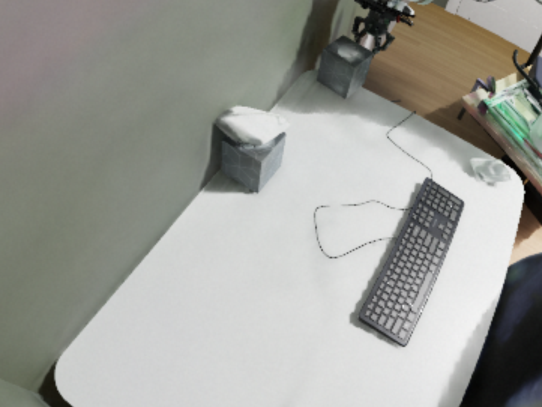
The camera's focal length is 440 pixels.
Camera-to-black chair located at (535, 376) range (cm)? No need to be exact. 75 centimetres
Does the gap between the lens and the black keyboard located at (433, 223) exceed 78 centimetres? Reply YES or NO. YES
Compare the tissue box located at (344, 74) with the point at (424, 53): which one is closer to the camera? the tissue box located at (344, 74)
